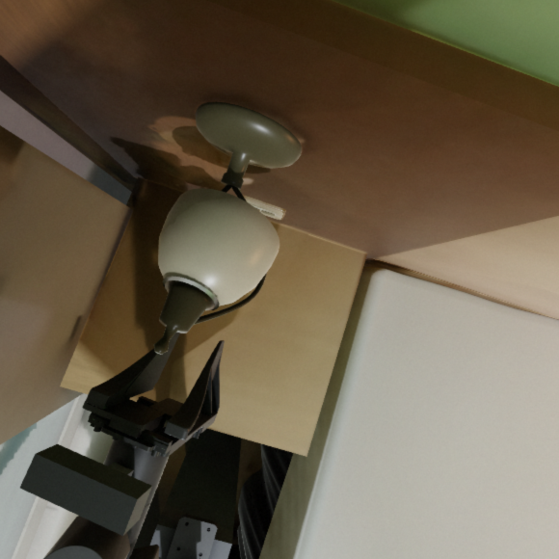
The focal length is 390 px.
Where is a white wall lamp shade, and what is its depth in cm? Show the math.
Pixel: (213, 261)
Opposite edges: (159, 267), (266, 272)
Size in the image = √((266 - 159)² + (272 - 267)²) = 107 px
True size ≈ 9.5 cm
Depth = focal length · true size / size in the image = 390 · 9.5 / 107 = 34.6 cm
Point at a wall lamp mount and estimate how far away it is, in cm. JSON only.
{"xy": [272, 141], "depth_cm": 34.3}
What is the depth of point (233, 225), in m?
0.332
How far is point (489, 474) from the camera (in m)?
0.785
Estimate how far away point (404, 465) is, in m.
0.765
